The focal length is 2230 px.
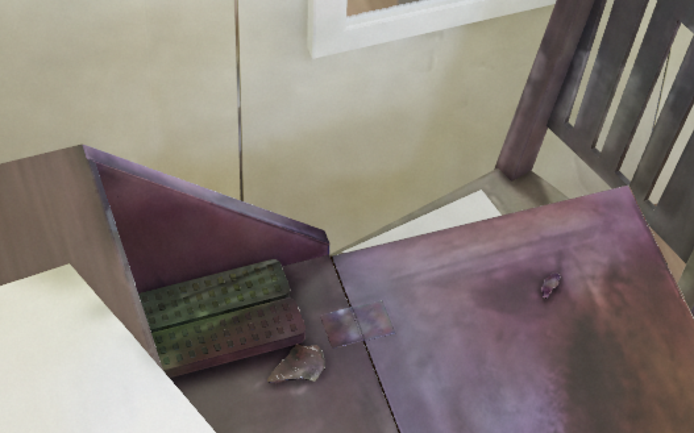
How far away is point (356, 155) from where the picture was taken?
117.62 inches

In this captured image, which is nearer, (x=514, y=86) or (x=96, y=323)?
(x=96, y=323)

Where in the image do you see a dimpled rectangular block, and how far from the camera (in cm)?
[265,328], 221.3 cm

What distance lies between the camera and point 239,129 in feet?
9.400

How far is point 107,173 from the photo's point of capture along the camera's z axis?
81.29 inches

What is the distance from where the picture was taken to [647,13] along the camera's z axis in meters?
2.941

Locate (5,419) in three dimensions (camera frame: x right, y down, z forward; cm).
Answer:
(-28.6, 17.0, 187.6)

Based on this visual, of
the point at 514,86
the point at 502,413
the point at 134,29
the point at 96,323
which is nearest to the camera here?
the point at 96,323

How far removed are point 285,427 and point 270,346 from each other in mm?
87

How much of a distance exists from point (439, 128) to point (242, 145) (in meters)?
0.282

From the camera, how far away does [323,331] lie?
2237 mm

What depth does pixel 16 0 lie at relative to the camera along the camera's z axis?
2.531 meters

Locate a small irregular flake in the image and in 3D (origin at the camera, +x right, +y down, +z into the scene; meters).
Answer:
(290, 367), at (-0.056, 0.150, 2.205)

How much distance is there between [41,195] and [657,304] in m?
0.655

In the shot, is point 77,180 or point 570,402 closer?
point 77,180

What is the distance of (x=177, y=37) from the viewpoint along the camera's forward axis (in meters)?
2.679

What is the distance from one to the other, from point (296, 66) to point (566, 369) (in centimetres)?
72.1

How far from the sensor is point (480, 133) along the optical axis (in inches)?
119.62

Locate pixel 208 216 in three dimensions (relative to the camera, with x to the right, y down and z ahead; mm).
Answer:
(-134, 0, 2171)
